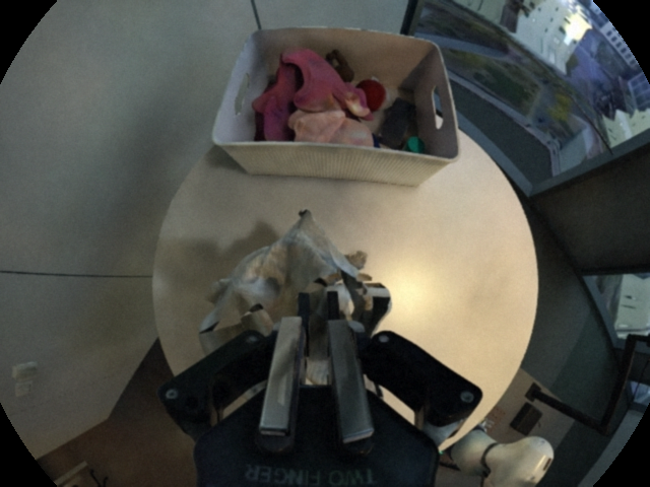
[INFO] farther target (pixel (448, 119), pixel (184, 308)): Pixel (184, 308)
[INFO] pixel (511, 316) observed depth: 44.2 centimeters
[INFO] pixel (71, 292) or pixel (246, 100) nearer camera: Pixel (246, 100)
[INFO] pixel (511, 315) depth estimate: 44.3 centimeters
[INFO] true distance pixel (446, 103) to pixel (511, 315): 46.9 centimeters
